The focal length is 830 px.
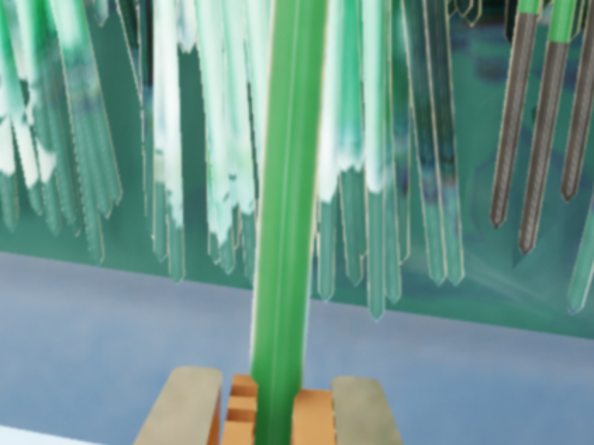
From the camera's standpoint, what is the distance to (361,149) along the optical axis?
13.9 cm

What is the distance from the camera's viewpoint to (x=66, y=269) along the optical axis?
18.2 centimetres

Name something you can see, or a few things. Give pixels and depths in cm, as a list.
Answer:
- thin rod (514, 111): 13.6 cm
- green rod (283, 304): 6.3 cm

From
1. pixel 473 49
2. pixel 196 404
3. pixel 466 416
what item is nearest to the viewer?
pixel 196 404

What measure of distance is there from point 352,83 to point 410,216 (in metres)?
0.026

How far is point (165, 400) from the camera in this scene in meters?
0.062

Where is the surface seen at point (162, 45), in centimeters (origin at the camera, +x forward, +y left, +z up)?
(14.0, 2.3, 3.0)

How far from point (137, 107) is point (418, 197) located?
0.060 meters

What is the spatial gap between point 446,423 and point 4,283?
3.75 inches

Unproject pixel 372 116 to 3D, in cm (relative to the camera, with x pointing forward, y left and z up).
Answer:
(13.4, -1.2, 1.7)

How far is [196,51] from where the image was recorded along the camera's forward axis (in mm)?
167

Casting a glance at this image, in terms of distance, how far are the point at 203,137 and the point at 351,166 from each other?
0.120ft

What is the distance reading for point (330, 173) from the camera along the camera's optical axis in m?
0.139

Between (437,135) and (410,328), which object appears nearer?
(437,135)

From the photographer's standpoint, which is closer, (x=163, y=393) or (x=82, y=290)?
(x=163, y=393)

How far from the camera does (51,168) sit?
6.17 inches

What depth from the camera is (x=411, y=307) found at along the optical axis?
15.8 centimetres

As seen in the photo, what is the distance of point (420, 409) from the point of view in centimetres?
13.4
